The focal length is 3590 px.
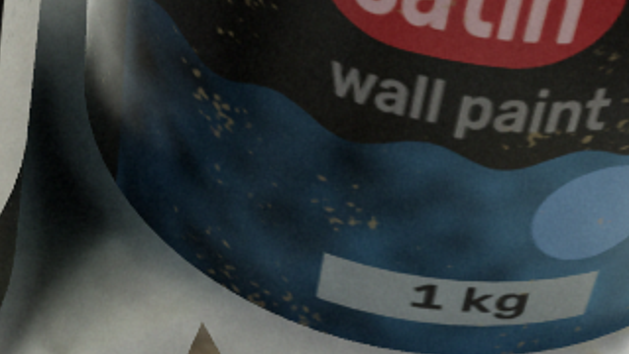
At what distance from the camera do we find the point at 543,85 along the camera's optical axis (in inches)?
18.55

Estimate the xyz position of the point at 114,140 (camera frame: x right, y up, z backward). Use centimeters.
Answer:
(-2.9, 0.5, -52.4)

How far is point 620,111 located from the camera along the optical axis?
47.9cm

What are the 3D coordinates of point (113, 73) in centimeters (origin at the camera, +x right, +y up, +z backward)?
(-2.9, 1.5, -51.6)

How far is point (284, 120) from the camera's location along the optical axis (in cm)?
48.6

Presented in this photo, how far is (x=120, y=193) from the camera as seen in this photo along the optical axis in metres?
0.528

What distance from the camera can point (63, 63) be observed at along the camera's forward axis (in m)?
0.546

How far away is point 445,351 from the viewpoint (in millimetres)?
513

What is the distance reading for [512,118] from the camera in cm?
47.6

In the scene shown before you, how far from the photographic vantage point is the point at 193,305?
51.4cm

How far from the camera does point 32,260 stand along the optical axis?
0.516m
